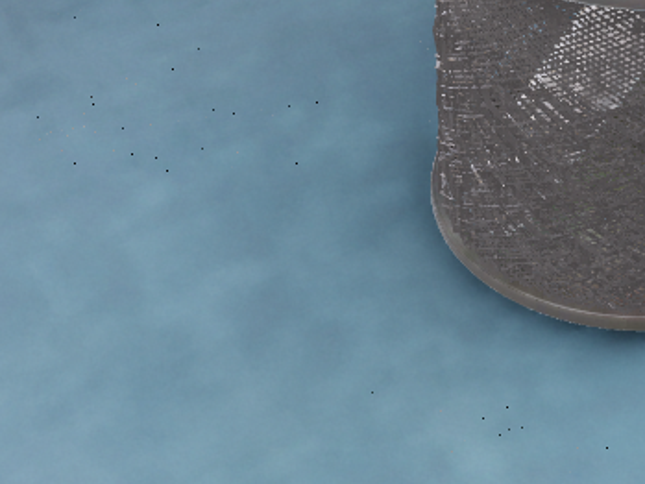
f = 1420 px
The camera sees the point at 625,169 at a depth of 26.5 cm.
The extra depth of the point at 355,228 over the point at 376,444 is 4.5 cm.
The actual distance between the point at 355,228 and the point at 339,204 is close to 0.9 cm.
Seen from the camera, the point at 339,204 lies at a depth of 32.8 cm.
